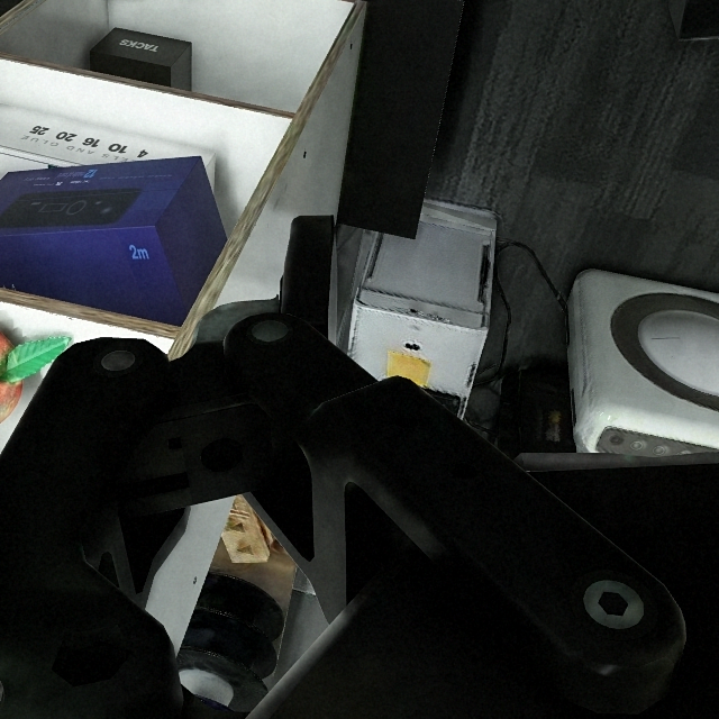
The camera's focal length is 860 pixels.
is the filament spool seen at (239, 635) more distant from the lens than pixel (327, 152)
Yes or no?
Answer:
yes
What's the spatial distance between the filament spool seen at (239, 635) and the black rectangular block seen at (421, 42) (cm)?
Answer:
roughly 87.5 cm
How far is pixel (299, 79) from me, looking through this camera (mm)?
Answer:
The camera is 1021 mm from pixel (299, 79).
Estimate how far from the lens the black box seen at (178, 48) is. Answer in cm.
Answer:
Close to 99.5 cm.
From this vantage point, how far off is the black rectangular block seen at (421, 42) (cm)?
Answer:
Maybe 98.1 cm.
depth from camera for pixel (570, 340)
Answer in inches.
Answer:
62.4 in from the camera.
